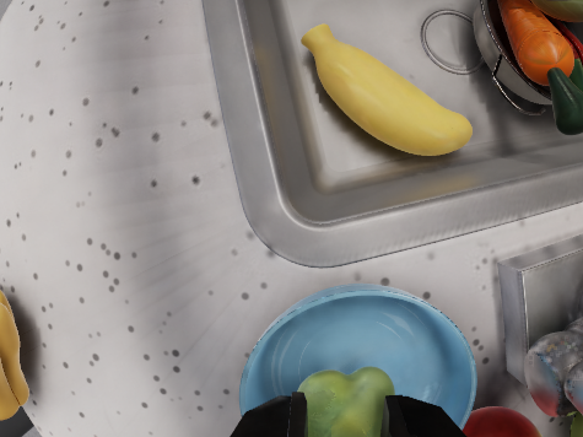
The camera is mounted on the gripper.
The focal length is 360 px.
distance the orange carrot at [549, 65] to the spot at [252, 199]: 14.2 cm.
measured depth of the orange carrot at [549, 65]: 12.2 cm.
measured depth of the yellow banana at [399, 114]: 15.1 cm.
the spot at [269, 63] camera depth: 14.3 cm.
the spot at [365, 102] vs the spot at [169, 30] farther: The spot at [365, 102].
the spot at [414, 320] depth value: 11.8 cm.
